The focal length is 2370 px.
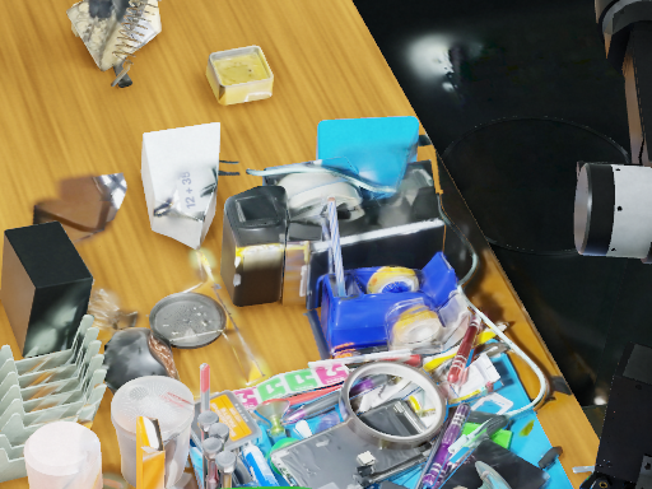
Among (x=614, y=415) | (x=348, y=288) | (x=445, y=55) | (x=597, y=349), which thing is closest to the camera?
(x=614, y=415)

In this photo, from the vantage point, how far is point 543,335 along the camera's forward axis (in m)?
2.620

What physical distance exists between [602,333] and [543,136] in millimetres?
233

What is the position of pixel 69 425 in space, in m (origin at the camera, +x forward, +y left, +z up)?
(1.888, 0.205, -0.145)

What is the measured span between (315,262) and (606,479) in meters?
0.447

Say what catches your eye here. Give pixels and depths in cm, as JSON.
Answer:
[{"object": "black box", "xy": [49, 288], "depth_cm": 197.6}, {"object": "blue tape dispenser", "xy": [355, 317], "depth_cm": 205.0}, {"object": "tape ring", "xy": [372, 436], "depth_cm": 196.3}]

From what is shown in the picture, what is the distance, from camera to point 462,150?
2669 mm

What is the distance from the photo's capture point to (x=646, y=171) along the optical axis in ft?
5.016

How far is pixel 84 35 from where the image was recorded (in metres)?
2.335

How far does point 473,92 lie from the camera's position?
3249 mm

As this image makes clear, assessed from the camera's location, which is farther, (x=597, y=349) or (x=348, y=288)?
(x=597, y=349)

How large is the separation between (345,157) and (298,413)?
0.273 metres

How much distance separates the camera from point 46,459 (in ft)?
6.111

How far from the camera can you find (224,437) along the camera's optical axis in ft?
6.027

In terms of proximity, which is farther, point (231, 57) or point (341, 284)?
point (231, 57)

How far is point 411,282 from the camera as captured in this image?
205.9 centimetres

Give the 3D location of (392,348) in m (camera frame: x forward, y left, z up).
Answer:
(2.061, -0.058, -0.090)

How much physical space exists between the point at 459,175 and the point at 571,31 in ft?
2.399
